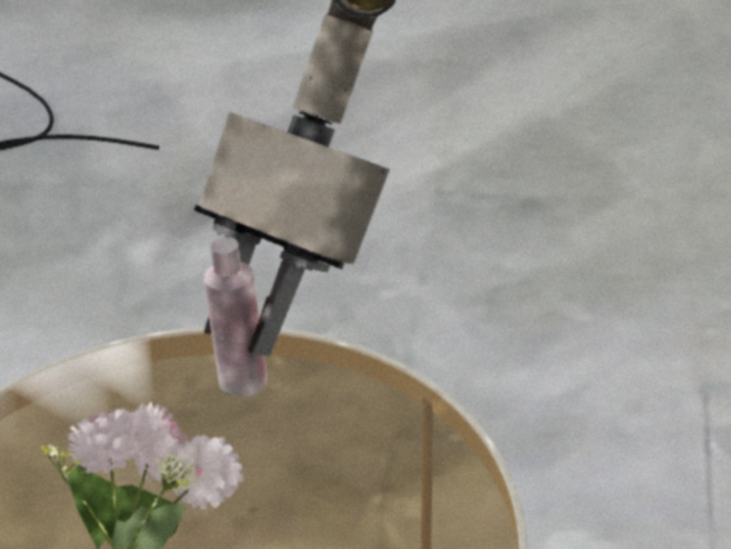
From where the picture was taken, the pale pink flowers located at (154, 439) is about 4.7 ft away.
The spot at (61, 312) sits 8.0 ft from the camera.
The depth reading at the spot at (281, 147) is 4.3 ft.
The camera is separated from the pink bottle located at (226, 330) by 4.3 ft.
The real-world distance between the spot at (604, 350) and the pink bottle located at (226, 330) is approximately 3.6 ft.
